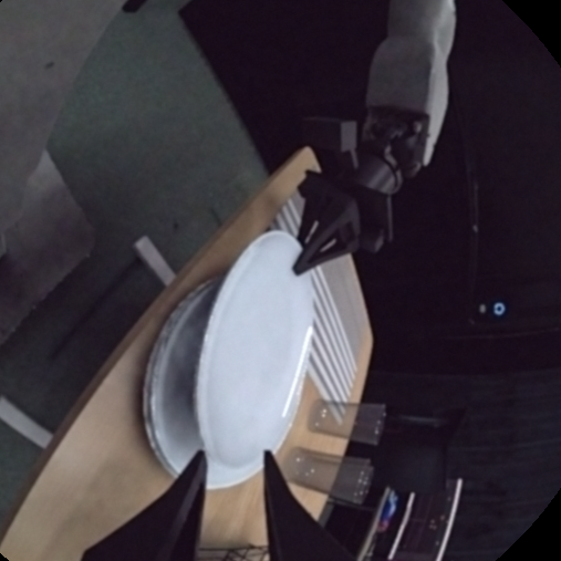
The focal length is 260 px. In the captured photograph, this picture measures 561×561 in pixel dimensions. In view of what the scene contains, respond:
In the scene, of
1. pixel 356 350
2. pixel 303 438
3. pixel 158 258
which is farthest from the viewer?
pixel 158 258

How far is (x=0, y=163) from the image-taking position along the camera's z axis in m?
0.068

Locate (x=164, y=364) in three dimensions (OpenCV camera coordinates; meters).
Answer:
(-0.072, 0.053, 0.144)

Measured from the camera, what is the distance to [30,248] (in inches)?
12.86

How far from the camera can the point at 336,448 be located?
1.580 feet

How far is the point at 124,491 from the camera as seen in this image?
4.52 inches

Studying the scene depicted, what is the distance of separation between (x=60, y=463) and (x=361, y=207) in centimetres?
32.7

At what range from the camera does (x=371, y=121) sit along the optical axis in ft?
0.930

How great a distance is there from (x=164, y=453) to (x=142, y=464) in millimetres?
33

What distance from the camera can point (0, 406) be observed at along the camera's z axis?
30.9 cm

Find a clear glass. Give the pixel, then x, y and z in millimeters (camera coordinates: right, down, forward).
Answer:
[320, 470], at (57, 238, 261)

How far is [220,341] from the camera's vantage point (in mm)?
153

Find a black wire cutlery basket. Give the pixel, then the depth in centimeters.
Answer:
[231,551], 15.0 centimeters

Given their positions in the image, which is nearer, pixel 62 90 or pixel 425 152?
pixel 62 90

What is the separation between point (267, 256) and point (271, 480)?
153 millimetres

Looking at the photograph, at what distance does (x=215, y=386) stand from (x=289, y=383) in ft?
0.456

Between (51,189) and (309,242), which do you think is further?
(51,189)

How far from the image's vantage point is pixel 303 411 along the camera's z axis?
34.6 centimetres

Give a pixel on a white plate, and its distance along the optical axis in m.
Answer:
[279,311], 0.235 m

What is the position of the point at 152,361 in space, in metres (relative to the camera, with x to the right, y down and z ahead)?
(-0.077, 0.050, 0.138)
